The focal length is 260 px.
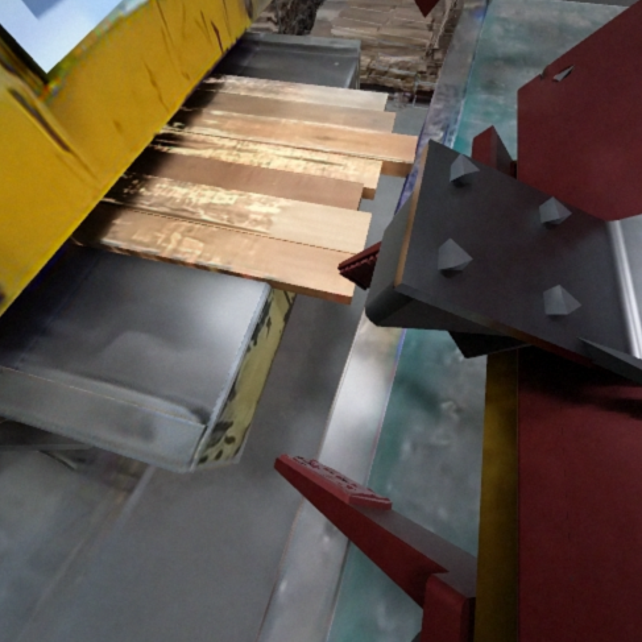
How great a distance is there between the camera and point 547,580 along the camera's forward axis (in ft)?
0.112

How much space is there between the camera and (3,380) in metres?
0.206

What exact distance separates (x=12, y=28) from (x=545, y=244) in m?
0.299

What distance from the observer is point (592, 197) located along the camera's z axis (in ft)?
0.160

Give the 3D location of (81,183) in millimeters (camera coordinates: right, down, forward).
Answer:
(-215, -124, 226)

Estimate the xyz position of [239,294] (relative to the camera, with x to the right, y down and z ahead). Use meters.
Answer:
(-0.077, -0.026, 0.242)

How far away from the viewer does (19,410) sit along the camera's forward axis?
0.644 feet

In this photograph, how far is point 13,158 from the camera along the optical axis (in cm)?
18.2

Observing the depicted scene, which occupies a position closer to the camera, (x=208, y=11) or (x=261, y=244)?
(x=261, y=244)

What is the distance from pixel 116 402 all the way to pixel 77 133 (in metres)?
0.229

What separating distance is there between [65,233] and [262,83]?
35.3 cm

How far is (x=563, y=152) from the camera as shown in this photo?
0.057 m

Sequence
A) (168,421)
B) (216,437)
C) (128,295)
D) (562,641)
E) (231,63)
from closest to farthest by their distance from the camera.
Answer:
(562,641)
(168,421)
(216,437)
(128,295)
(231,63)

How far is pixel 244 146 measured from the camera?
12.58 inches

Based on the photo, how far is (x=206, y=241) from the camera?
0.258 metres

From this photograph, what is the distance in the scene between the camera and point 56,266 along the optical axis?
26.4 cm

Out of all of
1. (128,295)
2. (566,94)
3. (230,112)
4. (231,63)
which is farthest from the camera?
(231,63)

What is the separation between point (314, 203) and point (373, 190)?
0.236ft

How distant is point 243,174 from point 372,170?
153 millimetres

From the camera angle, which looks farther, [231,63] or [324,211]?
[231,63]

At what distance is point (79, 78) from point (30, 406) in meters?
0.268

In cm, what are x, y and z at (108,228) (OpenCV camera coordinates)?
(-22.4, -9.9, 26.7)
